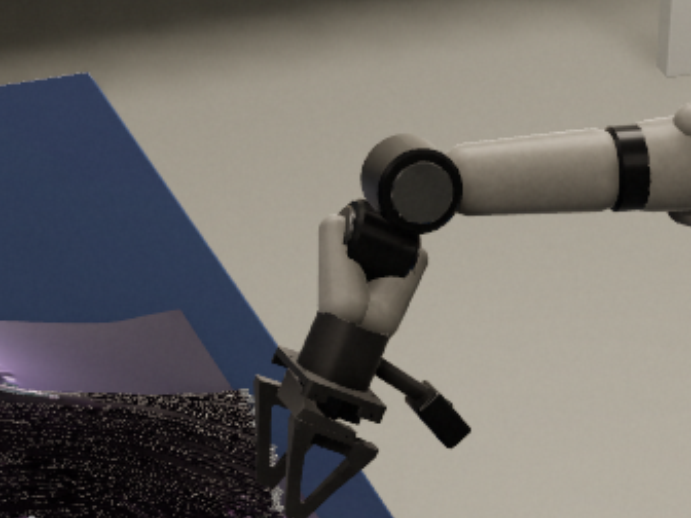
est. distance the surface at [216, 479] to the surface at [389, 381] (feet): 1.4
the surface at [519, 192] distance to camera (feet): 11.8
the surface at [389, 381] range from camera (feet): 11.9
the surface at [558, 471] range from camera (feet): 17.9
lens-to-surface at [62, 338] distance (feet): 13.9
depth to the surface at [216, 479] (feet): 13.2
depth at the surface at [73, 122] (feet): 15.0
